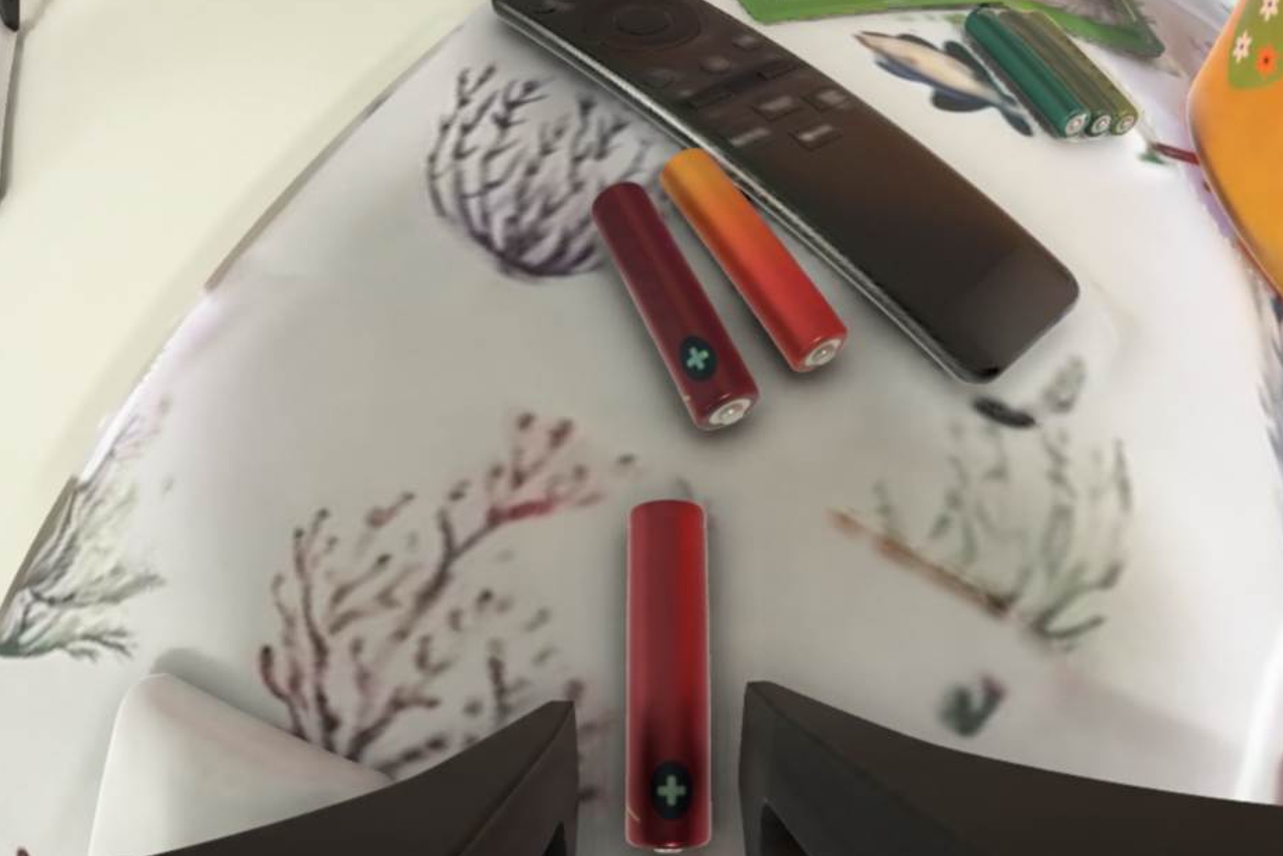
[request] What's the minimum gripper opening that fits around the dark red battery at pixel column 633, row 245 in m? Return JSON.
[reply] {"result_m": 0.01}
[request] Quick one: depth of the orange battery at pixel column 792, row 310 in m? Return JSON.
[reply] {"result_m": 0.10}
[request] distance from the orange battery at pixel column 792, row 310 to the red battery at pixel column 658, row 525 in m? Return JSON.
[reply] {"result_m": 0.04}
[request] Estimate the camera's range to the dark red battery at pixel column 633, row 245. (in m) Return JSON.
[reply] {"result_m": 0.10}
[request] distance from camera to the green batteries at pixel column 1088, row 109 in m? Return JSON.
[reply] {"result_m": 0.12}
